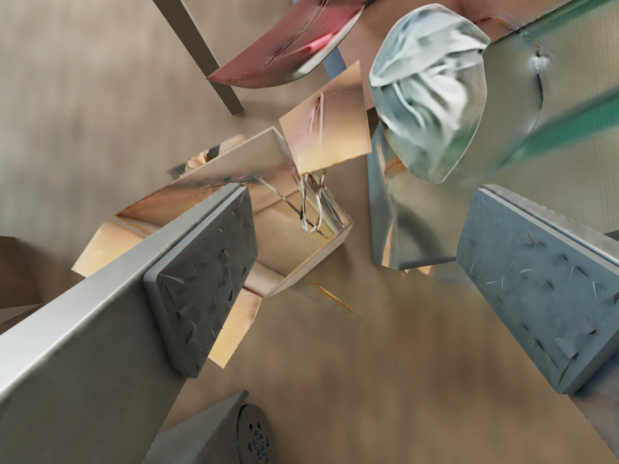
When the spot at pixel column 448, row 271 and the crumpled bag at column 414, row 103 are compared by distance to the camera, the closer is the crumpled bag at column 414, row 103.
Between the spot at pixel column 506, row 138 and the spot at pixel column 104, row 208, the one closer to the camera is the spot at pixel column 506, row 138.
In the depth comparison of the spot at pixel column 268, row 43 and the spot at pixel column 94, row 126, the closer one is the spot at pixel column 268, row 43.
The camera is separated from the spot at pixel column 207, row 130 by 85.7 cm.
A straight line from the crumpled bag at column 414, row 103 to the spot at pixel column 207, row 130 would be 73.3 cm long.
Straight-line distance, the spot at pixel column 448, row 271 to the spot at pixel column 268, row 43: 70.8 cm.
The distance of the spot at pixel column 506, row 138 from the spot at pixel column 48, row 381 is about 57.4 cm.
The camera is separated from the spot at pixel column 48, row 381 by 2.6 cm.
